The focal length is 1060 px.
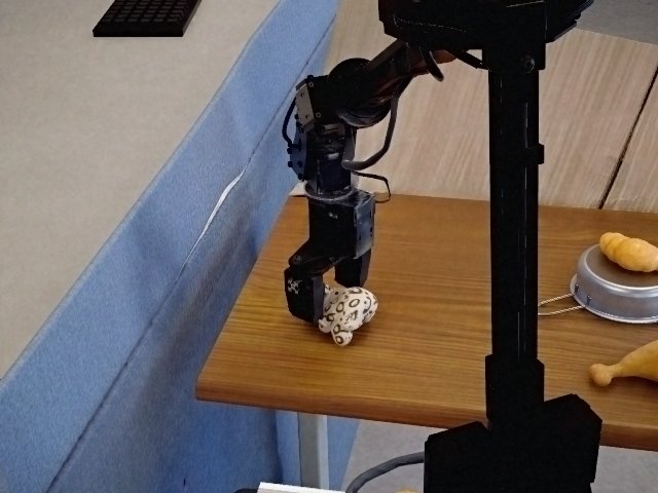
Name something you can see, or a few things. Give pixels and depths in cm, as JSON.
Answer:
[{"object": "white leopard spotted toy", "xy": [353, 307], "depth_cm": 87.9}, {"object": "chicken drumstick", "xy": [634, 363], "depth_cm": 82.7}, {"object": "croissant", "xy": [646, 257], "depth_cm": 90.3}]

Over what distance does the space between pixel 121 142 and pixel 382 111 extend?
1.760 feet

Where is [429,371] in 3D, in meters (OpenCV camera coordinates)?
(0.081, 0.101, 0.858)

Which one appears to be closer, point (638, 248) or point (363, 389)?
point (363, 389)

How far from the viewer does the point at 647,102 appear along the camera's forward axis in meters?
1.02

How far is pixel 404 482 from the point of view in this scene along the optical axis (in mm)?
1761

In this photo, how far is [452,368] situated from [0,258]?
437 millimetres

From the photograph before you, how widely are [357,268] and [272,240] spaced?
0.16 m

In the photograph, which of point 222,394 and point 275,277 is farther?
point 275,277

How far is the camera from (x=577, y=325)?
35.77 inches

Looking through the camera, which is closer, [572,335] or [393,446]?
[572,335]

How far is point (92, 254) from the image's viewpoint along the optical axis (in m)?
1.00

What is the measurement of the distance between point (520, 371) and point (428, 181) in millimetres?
523

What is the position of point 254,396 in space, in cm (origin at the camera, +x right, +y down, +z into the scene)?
(-5.9, 12.0, 84.4)

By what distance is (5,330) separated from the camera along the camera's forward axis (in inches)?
35.09

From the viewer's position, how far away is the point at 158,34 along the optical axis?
151.0 cm

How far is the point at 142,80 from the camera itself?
1.37 metres

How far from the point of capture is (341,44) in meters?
1.05
